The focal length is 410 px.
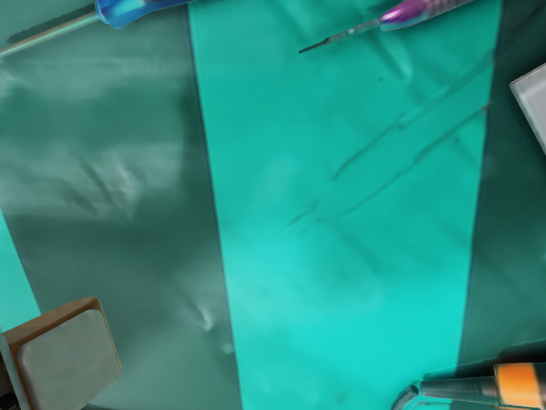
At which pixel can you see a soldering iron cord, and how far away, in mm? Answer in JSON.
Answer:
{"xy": [396, 405], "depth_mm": 174}

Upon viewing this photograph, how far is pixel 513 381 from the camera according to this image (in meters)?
0.149

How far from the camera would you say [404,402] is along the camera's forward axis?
0.172 metres

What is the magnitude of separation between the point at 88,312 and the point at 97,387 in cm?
2.0

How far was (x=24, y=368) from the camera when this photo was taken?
0.099m

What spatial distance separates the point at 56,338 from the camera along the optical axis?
10.6 centimetres

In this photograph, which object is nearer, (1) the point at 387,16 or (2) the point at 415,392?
(1) the point at 387,16

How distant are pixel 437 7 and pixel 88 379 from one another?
0.453 ft

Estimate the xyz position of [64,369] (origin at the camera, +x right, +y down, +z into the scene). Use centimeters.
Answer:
(-5.4, 4.3, 10.7)

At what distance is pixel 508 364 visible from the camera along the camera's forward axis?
0.155 metres

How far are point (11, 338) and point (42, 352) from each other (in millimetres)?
11

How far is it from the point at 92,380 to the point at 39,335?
19mm

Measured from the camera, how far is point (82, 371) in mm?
111

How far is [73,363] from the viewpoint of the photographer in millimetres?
109

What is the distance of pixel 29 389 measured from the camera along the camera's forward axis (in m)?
0.100

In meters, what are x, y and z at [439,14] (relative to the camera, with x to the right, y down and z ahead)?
(0.046, -0.053, 0.111)

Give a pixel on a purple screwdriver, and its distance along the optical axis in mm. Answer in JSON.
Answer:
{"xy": [432, 0], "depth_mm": 108}

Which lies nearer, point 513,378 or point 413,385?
point 513,378

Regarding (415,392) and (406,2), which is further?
(415,392)
